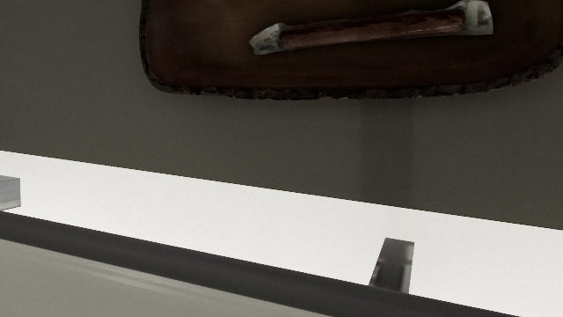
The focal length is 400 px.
The estimated depth of the surface at column 464, row 155 from the camera is 44 cm.
Looking through the camera, the surface at column 473, row 80 is about 38 cm away.
The distance between the lens and the brown snack stick at column 273, row 37 is 47 cm.
